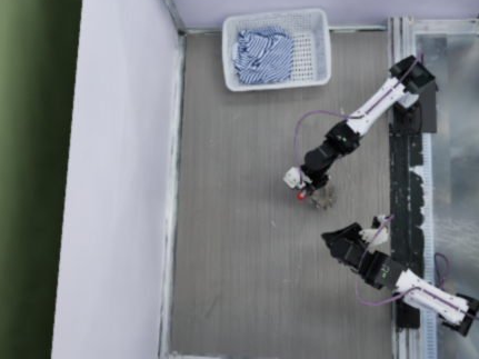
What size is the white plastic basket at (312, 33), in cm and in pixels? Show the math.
Actual size ≈ 35.6 cm
Edge pixels: (222, 54), (329, 45)
Size in pixels = √((329 − 222)² + (54 − 45)²) = 107 px
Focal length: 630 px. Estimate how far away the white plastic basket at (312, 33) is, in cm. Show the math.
Distance = focal length × actual size ÷ size in pixels = 630 × 35.6 ÷ 107 = 209.6 cm
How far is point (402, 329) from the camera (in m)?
1.964
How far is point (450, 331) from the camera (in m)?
1.938
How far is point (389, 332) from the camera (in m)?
1.968
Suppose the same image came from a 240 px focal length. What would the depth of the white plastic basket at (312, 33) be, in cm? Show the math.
Distance = focal length × actual size ÷ size in pixels = 240 × 35.6 ÷ 107 = 79.9 cm
